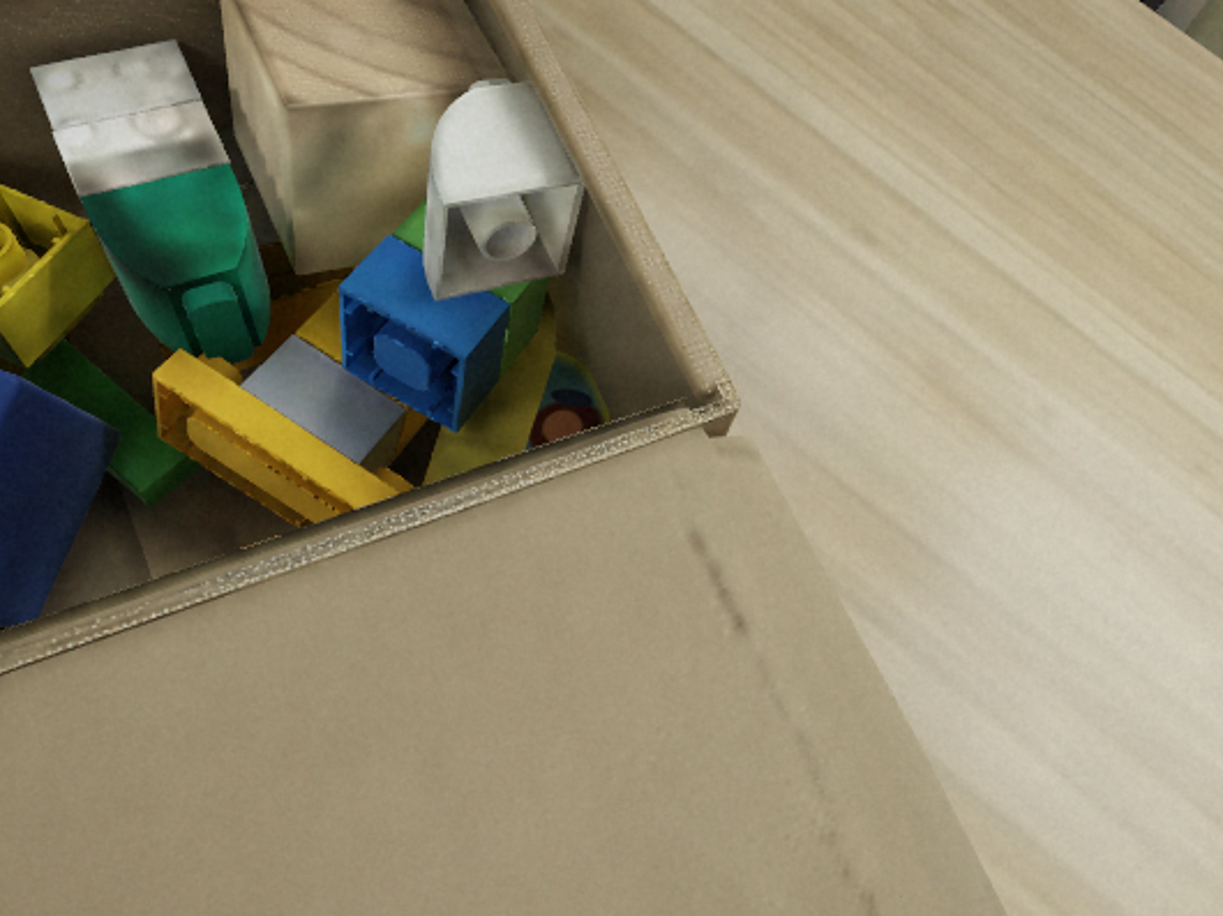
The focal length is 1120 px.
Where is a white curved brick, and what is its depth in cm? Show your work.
Position in the image: (497, 238)
Edges: (504, 78), (504, 285)
Span in pixels = 285 - 78 = 207 px
True span ≈ 4.5 cm
Distance from the camera = focal length · true span / span in pixels = 1120 · 4.5 / 207 = 24.3 cm
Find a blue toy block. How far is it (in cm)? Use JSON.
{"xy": [469, 344], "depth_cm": 24.6}
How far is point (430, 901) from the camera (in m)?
0.17
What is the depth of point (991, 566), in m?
0.34
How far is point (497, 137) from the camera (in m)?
0.23
